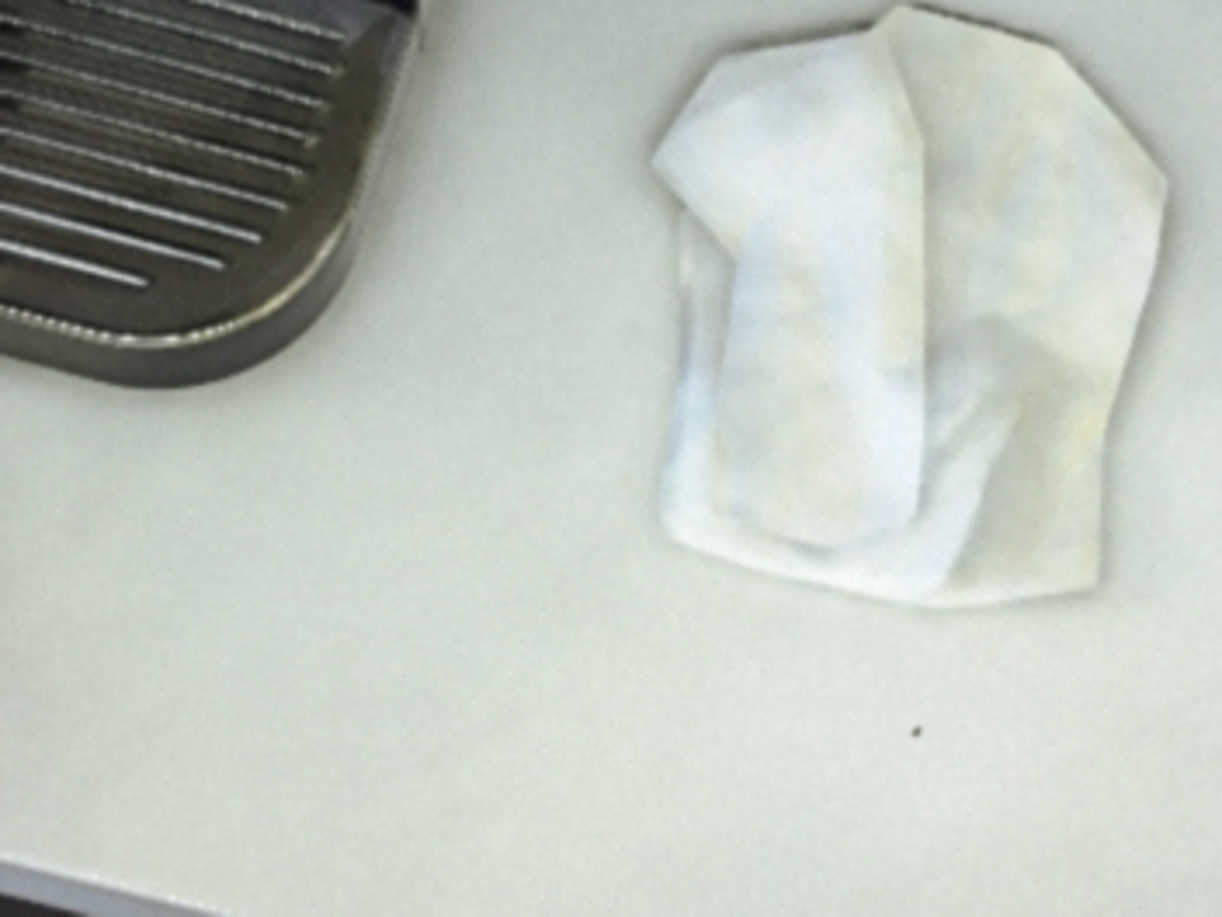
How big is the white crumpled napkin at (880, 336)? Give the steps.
True span ≈ 17.0 cm
Endpoints: (834, 586), (940, 16)
Span in pixels = √((940 − 834)² + (586 − 16)²) = 580 px
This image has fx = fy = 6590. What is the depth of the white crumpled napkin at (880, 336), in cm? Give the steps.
Distance from the camera = focal length × true span ÷ span in pixels = 6590 × 17.0 ÷ 580 = 193.2 cm
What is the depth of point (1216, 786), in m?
1.817
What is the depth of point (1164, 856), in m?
1.809
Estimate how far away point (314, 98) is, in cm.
183.1
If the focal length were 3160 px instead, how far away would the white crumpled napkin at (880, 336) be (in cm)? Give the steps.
Distance from the camera = focal length × true span ÷ span in pixels = 3160 × 17.0 ÷ 580 = 92.6 cm
